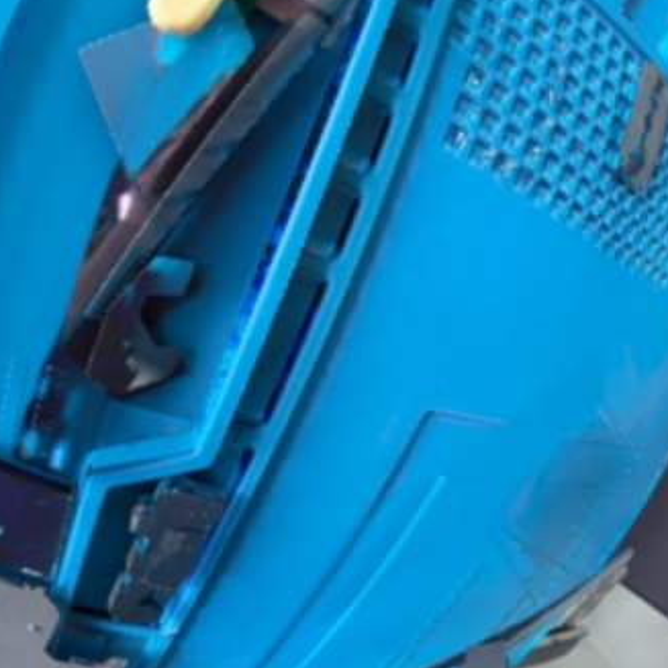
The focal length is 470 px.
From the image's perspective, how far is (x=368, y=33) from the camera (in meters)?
0.08

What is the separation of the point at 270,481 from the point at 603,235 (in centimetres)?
11.9

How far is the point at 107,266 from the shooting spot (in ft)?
0.26

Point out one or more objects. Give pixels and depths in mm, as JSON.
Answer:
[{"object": "long thin dark strip", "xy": [248, 111], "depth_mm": 75}, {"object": "translucent pick", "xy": [166, 99], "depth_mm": 70}, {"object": "dark grey hooked fragment", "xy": [123, 338], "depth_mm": 83}]

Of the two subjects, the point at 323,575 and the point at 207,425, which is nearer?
the point at 207,425

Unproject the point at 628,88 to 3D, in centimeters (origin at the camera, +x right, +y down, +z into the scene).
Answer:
(9.8, -7.1, 11.7)

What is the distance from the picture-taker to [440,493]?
137mm

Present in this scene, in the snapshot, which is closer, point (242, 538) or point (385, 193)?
point (385, 193)

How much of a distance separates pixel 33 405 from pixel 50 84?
0.07 m

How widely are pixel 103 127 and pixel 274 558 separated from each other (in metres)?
0.12

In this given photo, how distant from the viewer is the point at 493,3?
0.09m

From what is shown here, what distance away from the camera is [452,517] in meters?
0.14

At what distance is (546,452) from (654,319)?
0.06 m

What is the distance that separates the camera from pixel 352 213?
0.312 feet

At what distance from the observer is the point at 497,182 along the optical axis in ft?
0.35

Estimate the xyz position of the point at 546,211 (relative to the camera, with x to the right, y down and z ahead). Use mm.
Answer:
(58, -30, 116)

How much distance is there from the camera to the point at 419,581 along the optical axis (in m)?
0.15

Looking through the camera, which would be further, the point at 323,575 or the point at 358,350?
the point at 323,575
